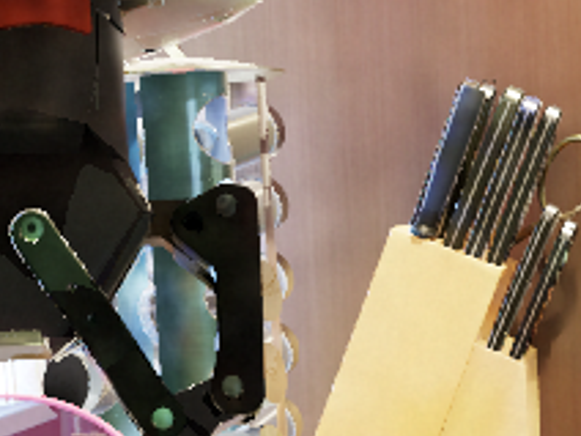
Question: So how far away from us is the kitchen knife at column 475, row 201 in this picture (cm)? No need to be exact. Leave out the unit.
Answer: 101

Question: Where along the depth axis is the spot at column 209, row 218, counting from the camera (cm)? No need to be exact. Leave out the unit.
Answer: 35

Question: Of the spot at column 272, row 220 and the spot at column 239, row 409, which one is farther from the camera?
Answer: spot at column 272, row 220

Question: Ranking the spot at column 245, row 346 and the spot at column 360, row 168 by distance from the camera, which comes out farther?
Answer: spot at column 360, row 168

Question: I'd like the distance from the camera to the spot at column 467, row 215. Report lengths in cm. No need to be exact. Leave out the unit.
Answer: 101

